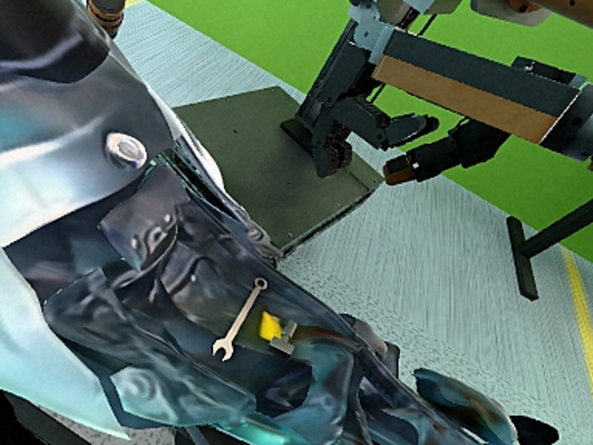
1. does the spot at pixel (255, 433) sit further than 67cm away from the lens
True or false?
False.
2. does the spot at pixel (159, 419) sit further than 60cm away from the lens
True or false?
False.
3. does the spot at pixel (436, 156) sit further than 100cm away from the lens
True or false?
False.
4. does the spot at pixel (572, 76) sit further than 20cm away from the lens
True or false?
True.
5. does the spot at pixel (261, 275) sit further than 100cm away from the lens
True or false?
False.
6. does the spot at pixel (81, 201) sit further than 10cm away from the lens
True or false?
True.
